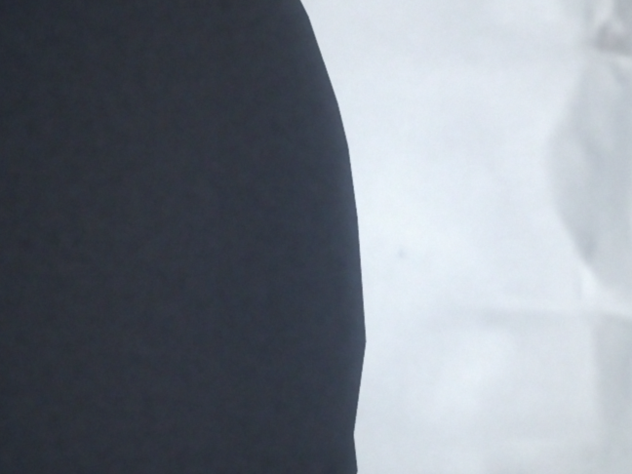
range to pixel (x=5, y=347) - 12.8 cm.
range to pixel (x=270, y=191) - 12.6 cm.
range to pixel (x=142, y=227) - 12.7 cm.
